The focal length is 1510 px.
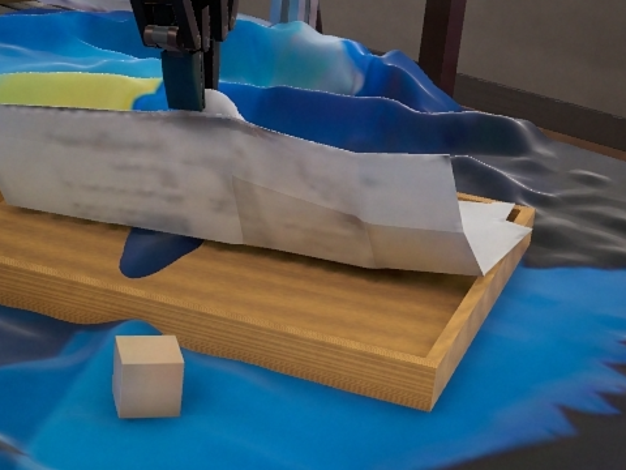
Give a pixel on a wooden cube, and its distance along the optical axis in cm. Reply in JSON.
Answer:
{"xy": [137, 368], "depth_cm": 72.1}

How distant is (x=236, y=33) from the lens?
1.268m

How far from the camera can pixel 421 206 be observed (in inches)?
31.83

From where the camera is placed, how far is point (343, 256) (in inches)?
34.60

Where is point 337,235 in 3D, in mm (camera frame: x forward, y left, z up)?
(862, -14, 0)

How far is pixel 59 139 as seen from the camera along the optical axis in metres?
0.879

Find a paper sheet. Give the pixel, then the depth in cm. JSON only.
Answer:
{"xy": [270, 187], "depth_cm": 84.9}

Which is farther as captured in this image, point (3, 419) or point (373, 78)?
point (373, 78)

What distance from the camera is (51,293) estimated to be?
0.820 metres

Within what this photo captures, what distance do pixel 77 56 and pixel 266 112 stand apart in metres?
0.243

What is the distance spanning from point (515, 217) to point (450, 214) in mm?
190

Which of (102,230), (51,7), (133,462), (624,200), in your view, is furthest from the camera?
(51,7)

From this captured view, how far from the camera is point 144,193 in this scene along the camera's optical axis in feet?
2.933

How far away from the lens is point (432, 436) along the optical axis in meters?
0.746

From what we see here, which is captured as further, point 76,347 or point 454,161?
point 454,161

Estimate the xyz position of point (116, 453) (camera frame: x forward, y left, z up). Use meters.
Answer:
(0.700, 0.091, -0.101)

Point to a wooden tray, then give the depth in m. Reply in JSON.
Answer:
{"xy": [253, 333], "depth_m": 0.787}

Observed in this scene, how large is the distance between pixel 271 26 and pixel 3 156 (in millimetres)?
435

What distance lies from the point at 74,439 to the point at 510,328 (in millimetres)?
284

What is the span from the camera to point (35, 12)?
142.0 centimetres
